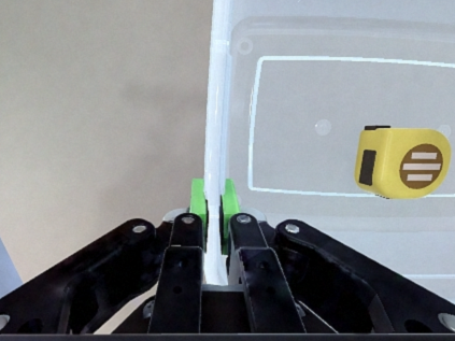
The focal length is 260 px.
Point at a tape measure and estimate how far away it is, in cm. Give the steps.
Position in the image: (416, 161)
Edge pixels: (400, 198), (405, 128)
Size in the image = √((405 - 400)² + (198 - 128)²) = 70 px
True size ≈ 5.5 cm
Distance = focal length · true size / size in the image = 260 · 5.5 / 70 = 20.4 cm
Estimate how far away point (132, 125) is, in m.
0.223
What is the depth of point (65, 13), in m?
0.204
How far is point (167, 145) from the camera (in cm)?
22.8
